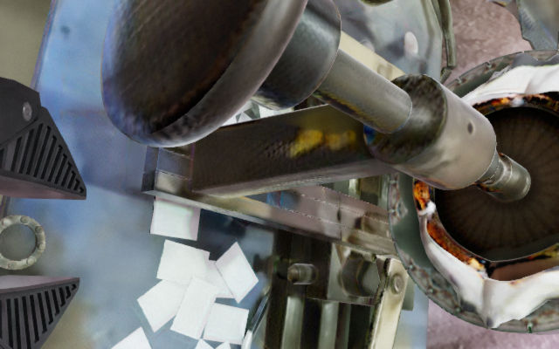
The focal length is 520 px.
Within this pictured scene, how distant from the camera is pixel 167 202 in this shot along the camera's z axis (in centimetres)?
25.2

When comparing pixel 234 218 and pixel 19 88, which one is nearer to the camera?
pixel 19 88

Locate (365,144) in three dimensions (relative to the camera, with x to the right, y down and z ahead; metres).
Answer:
(0.023, -0.008, 0.142)

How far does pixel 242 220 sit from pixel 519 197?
14.5 cm

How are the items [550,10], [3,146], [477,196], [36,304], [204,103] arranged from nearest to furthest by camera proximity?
[204,103]
[3,146]
[36,304]
[477,196]
[550,10]

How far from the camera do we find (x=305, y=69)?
0.308 feet

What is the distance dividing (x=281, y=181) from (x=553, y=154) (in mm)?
90

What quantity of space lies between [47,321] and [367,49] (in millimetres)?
212

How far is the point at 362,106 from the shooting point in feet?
0.38

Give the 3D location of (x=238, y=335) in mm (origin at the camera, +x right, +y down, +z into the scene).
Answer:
(-22, 85, 276)

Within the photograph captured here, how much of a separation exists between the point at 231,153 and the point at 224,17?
0.373ft

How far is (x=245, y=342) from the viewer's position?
27.4cm

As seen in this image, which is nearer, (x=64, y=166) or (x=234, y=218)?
(x=64, y=166)

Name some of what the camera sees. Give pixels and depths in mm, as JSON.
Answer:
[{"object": "pale studded ring", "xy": [36, 252], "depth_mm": 206}, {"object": "metal spindle", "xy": [217, 66], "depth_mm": 71}]

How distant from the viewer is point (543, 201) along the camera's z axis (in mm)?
170

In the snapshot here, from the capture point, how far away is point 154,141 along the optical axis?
3.29 inches

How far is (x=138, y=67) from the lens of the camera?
0.09 m

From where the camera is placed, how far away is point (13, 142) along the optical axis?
5.92 inches
